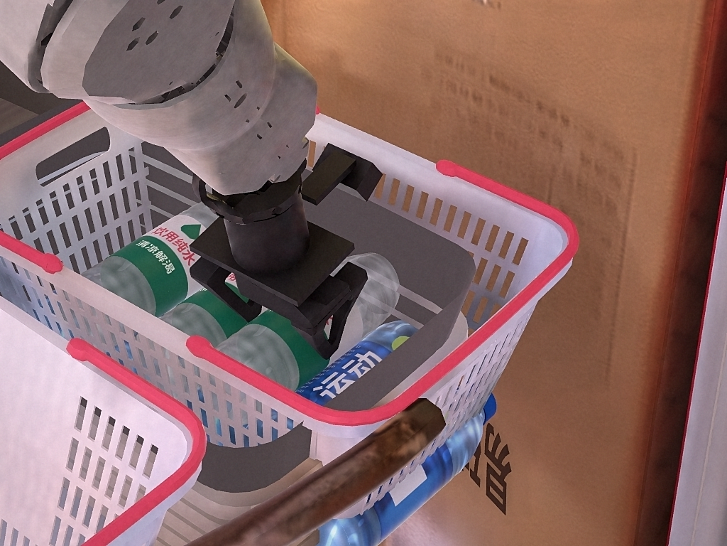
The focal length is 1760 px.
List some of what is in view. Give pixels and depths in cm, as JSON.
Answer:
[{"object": "metal basket stand", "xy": [313, 494], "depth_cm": 111.6}, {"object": "empty white basket", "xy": [57, 364], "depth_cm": 120.0}, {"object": "full white basket", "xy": [490, 204], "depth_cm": 138.8}]

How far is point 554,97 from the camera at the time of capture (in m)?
1.399

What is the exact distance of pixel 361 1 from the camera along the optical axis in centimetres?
148.2

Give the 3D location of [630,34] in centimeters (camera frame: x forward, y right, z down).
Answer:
(132.4, 20.1, -17.9)

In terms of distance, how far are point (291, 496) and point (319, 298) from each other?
0.192 m

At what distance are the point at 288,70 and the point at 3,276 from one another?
1.487 ft

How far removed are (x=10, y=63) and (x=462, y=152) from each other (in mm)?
792

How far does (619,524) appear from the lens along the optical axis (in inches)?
61.86

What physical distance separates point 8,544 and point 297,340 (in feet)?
0.851

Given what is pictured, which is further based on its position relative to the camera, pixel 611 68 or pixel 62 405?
pixel 611 68

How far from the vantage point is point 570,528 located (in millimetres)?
1616

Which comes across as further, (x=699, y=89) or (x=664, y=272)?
(x=664, y=272)

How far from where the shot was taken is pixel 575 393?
1.533 m

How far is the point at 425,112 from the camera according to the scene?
1.495m

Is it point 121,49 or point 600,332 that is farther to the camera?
point 600,332

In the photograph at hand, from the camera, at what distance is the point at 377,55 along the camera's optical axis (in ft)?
4.920

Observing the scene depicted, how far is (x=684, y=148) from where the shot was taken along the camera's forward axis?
1.339m

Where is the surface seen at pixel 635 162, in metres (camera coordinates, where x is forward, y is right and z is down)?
(1.376, 0.212, -0.086)
